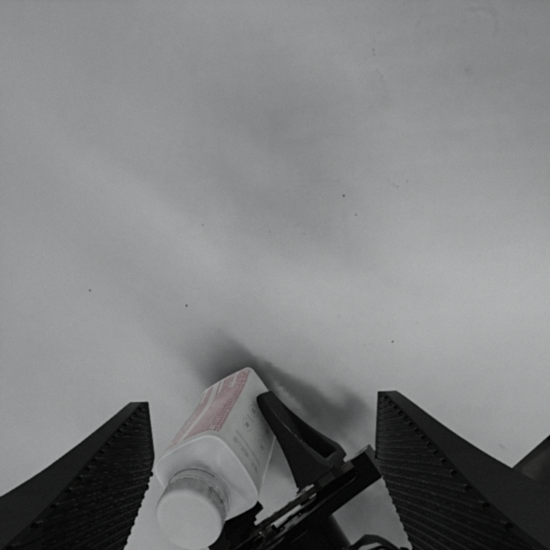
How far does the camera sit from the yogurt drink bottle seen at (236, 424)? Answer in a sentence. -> The distance between the lens and the yogurt drink bottle seen at (236, 424) is 247 mm.
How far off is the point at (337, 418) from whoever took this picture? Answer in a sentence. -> The camera depth at the point at (337, 418) is 320 mm.
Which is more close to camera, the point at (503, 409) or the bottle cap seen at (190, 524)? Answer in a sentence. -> Looking at the point at (503, 409) and the bottle cap seen at (190, 524), what sits nearer the lens is the bottle cap seen at (190, 524).
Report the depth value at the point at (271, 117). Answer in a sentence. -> Seen from the camera, the point at (271, 117) lies at a depth of 277 mm.
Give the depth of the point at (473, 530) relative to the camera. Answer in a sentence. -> From the lens, the point at (473, 530) is about 62 mm away.
